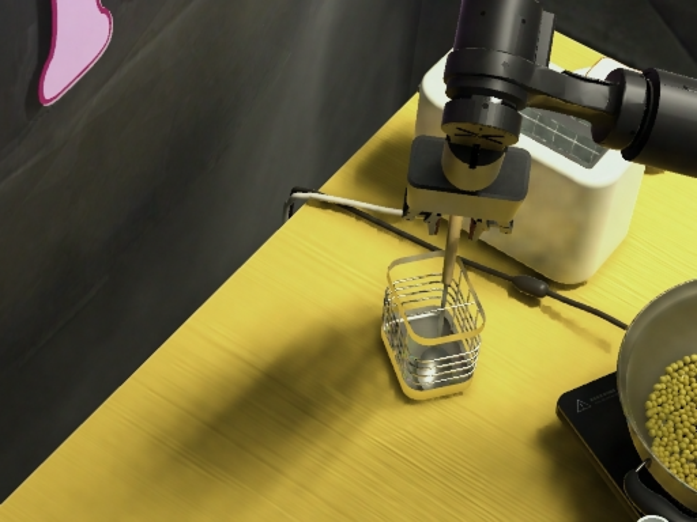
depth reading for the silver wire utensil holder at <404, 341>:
170 cm
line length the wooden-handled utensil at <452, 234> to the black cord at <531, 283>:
13 cm
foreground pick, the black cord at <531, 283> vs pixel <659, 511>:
Pixel <659, 511>
